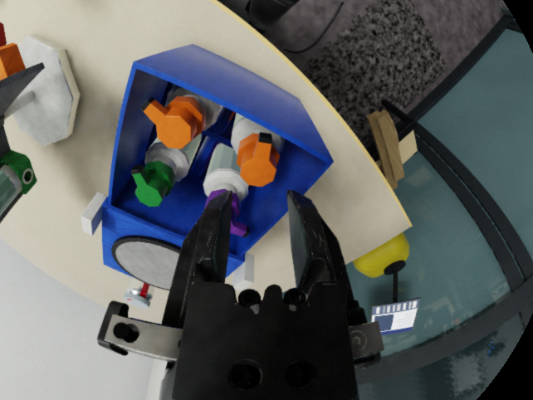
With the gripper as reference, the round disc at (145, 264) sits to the left.
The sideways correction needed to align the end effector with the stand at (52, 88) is 25 centimeters to the left.
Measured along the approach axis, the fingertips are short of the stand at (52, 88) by 11 centimeters.
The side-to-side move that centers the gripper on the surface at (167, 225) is 7 centimeters to the left.
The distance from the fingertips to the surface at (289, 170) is 5 centimeters.
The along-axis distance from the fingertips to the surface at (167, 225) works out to 2 centimeters.
